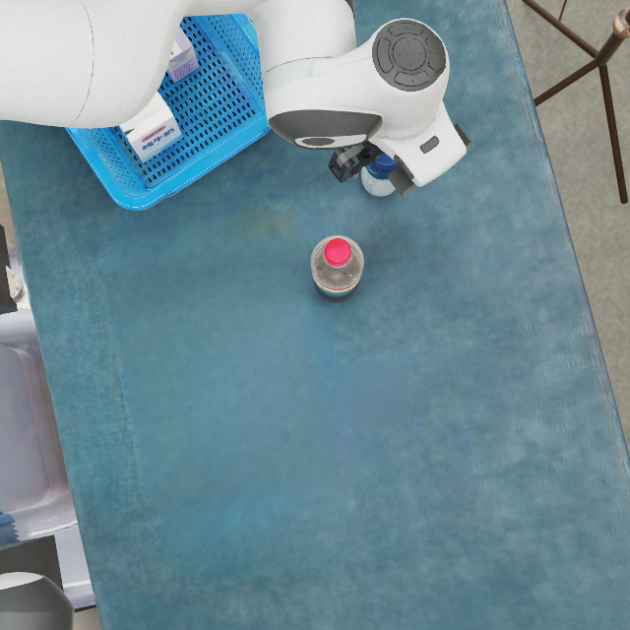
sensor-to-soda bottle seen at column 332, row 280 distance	1.4 meters
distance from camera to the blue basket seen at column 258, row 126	1.5 meters
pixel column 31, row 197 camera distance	1.6 meters
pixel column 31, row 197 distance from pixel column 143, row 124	0.2 meters
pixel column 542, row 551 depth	1.5 meters
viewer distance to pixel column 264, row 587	1.5 meters
